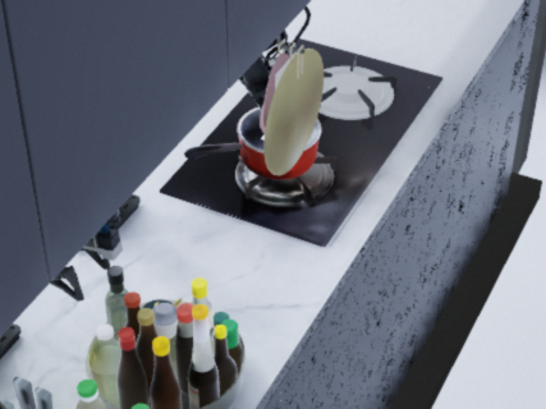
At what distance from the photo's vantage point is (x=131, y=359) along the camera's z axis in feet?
6.912

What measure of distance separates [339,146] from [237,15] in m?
1.245

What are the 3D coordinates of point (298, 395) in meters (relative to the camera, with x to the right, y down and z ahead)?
(0.054, 0.406, 2.526)

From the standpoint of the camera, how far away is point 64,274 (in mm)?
2040

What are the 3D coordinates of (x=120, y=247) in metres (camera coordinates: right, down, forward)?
(-0.262, 0.074, 2.053)

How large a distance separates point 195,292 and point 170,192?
0.529m

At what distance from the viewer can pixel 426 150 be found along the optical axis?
2.908 metres

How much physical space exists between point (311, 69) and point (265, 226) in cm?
69.9

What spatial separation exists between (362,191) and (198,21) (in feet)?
4.106

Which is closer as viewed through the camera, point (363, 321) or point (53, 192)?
point (53, 192)

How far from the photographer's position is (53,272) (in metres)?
1.424

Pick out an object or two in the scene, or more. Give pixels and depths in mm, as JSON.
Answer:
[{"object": "beige oval disc", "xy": [292, 104], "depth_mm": 2010}, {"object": "round white spice tray", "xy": [230, 394], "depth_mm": 2223}, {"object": "dark bottle", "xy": [131, 377], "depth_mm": 2125}, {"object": "brown bottle", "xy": [170, 394], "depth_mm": 2130}, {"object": "tall bottle", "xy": [201, 363], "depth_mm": 2122}, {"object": "stove burner", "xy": [320, 160], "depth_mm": 2799}]

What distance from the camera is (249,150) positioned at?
268.3cm

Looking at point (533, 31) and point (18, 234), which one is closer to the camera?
point (18, 234)

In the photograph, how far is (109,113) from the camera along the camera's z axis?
143.4cm

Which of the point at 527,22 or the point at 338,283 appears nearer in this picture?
the point at 338,283

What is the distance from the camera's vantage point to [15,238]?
4.352 ft

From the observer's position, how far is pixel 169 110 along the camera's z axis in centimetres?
157.8
